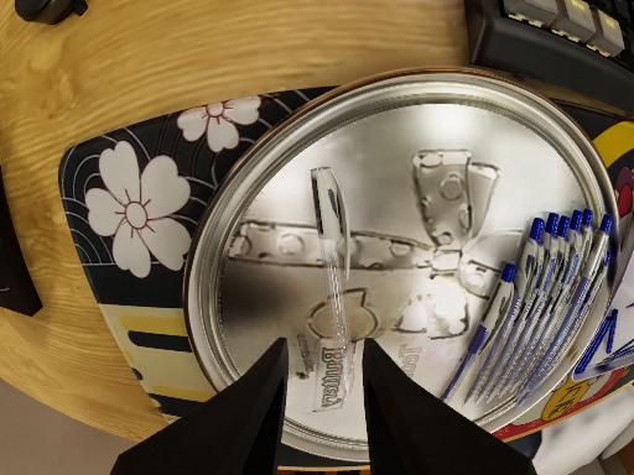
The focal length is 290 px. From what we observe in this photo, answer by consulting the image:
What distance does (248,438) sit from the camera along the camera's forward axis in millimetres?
51

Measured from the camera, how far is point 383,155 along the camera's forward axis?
111mm

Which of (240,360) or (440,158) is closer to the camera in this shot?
(440,158)

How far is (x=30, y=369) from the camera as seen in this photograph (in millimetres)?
216

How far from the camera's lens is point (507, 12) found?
6.9 cm

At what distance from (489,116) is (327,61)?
7.2 cm

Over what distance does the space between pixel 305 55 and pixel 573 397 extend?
1.193 feet

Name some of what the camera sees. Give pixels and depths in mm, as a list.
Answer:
- pen barrel (323,177): 106 mm

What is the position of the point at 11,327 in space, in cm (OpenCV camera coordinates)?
(-34.8, 10.2, 18.8)

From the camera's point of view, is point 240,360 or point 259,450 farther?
point 240,360

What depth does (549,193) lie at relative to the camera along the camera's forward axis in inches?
4.37

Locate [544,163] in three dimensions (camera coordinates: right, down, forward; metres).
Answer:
(0.108, -0.035, 0.106)

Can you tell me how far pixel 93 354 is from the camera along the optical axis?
0.18 metres

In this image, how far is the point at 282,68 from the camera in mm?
104

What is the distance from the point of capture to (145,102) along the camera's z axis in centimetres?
10.9

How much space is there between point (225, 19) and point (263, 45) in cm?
2.2

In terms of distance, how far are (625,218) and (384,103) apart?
18.2 centimetres

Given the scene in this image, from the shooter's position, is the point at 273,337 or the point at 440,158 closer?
the point at 440,158
